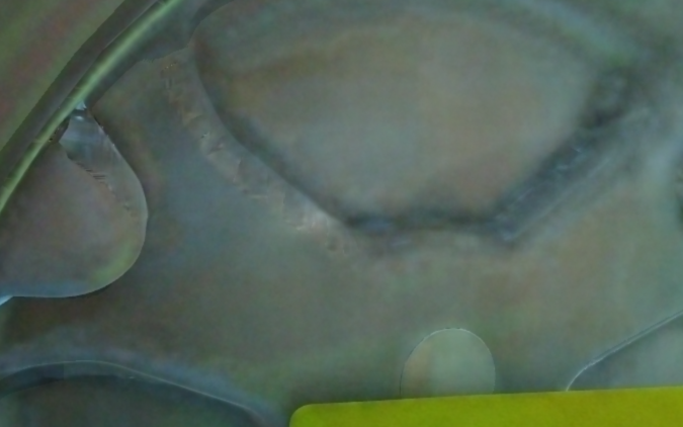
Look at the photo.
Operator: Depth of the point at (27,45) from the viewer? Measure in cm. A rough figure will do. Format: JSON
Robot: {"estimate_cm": 9}
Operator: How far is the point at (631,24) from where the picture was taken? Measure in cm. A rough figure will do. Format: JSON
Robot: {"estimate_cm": 22}
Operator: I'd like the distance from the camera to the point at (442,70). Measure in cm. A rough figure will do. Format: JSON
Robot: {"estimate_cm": 21}
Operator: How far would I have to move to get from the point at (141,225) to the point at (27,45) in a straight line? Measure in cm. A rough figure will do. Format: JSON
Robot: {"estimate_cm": 4}
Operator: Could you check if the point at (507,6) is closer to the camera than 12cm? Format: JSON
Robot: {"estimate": false}
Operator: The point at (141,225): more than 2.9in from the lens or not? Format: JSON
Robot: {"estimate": true}
